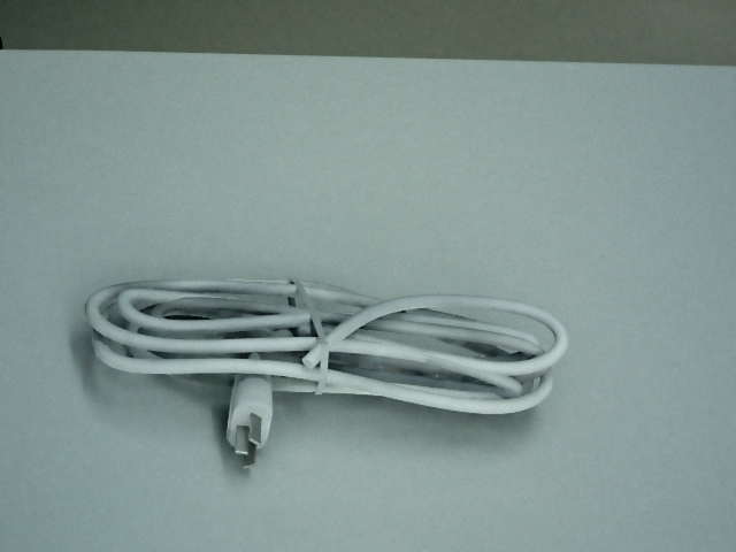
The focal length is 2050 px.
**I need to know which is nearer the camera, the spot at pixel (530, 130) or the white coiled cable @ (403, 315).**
the white coiled cable @ (403, 315)

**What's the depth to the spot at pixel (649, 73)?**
124.7 cm

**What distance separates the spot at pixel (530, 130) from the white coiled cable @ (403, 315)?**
24.0 cm

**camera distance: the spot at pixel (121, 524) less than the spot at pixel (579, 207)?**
yep

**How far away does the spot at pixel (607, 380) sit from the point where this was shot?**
103.7 cm

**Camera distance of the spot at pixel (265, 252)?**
106.5 cm

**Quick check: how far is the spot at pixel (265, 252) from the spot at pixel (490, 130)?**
18.1 cm

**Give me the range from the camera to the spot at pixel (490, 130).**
117.6 cm

